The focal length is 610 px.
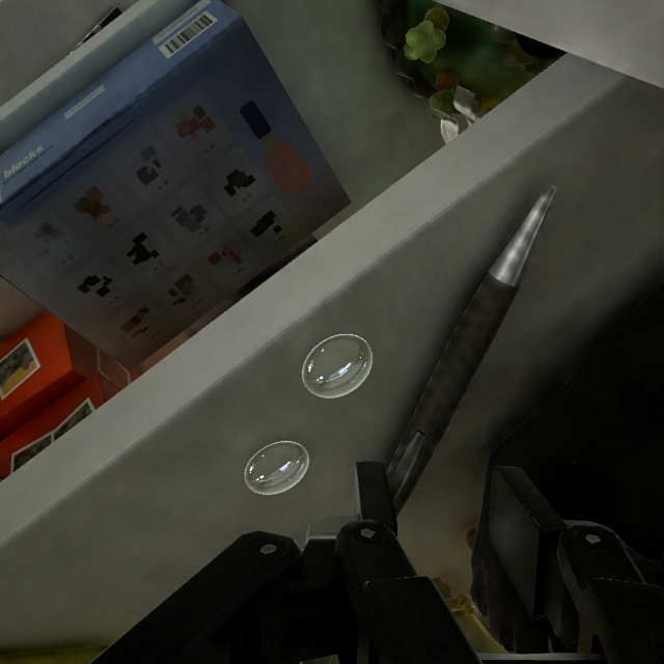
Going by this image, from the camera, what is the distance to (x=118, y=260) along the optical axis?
0.364 metres

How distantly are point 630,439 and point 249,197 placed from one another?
273 millimetres

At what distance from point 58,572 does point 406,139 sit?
399mm

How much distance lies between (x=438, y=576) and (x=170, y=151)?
260 millimetres

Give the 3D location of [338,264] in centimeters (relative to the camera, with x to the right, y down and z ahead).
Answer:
(0.2, -1.7, 15.2)

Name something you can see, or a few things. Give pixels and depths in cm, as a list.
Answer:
- blue box (154, 255): 37.2 cm
- pen (465, 338): 16.8 cm
- glass drop (265, 466): 16.6 cm

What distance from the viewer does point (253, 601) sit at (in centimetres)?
10.2

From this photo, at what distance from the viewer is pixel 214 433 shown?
0.520 ft

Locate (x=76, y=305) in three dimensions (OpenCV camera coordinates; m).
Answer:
(-0.155, -0.016, 0.369)

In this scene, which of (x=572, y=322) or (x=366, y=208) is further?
(x=572, y=322)

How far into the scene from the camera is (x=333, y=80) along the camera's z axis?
1.380ft

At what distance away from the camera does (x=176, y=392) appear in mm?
152

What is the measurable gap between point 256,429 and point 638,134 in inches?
5.02

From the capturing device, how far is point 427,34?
1.189 ft

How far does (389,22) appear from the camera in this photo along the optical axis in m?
0.400

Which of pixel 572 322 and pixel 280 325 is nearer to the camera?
pixel 280 325

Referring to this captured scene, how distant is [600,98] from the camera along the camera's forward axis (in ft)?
0.481

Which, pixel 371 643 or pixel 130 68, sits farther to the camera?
pixel 130 68
